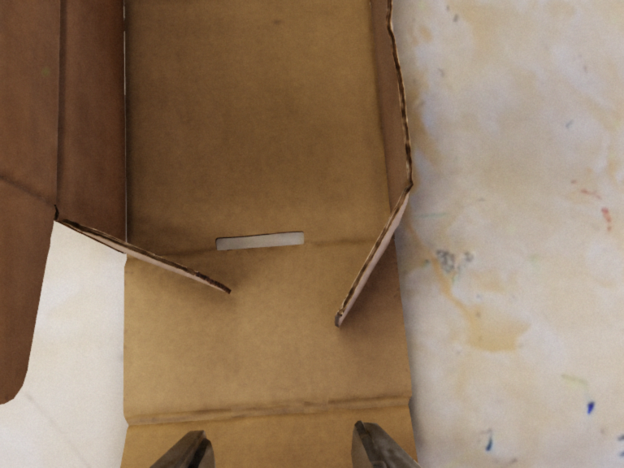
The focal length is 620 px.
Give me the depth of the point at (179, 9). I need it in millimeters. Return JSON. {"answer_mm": 227}
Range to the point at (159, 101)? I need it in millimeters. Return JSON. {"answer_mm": 219}
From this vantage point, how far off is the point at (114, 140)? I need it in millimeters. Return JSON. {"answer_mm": 204}
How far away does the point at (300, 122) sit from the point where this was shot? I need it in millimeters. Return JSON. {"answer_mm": 216}
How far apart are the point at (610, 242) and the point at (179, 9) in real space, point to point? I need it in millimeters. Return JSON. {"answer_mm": 172}
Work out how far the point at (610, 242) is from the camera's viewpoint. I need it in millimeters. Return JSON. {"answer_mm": 208}
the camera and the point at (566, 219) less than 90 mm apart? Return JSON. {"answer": false}
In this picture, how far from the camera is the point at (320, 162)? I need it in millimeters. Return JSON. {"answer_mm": 213}
